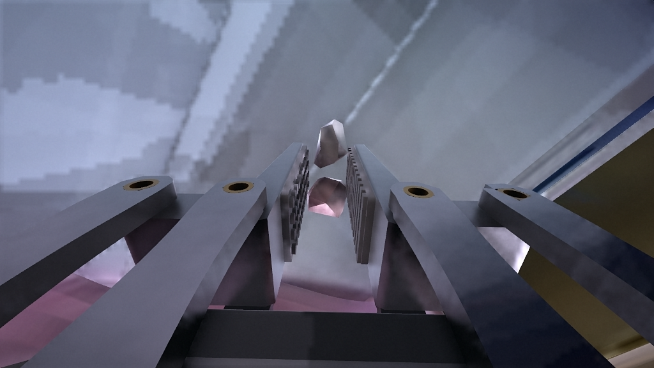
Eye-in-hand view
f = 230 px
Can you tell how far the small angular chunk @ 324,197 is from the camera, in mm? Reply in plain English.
The z-distance from the camera to the small angular chunk @ 324,197 is 105 mm.
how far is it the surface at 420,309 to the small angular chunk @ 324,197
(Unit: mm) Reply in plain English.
As the crow flies, the surface at 420,309 to the small angular chunk @ 324,197 is 61 mm.
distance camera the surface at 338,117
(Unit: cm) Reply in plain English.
The z-distance from the camera to the surface at 338,117 is 14.4 cm.
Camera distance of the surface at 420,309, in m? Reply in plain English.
The range from the camera to the surface at 420,309 is 0.053 m.
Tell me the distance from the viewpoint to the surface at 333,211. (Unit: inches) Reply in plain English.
The distance from the camera to the surface at 333,211 is 4.4 in.
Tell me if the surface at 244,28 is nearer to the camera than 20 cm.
Yes.
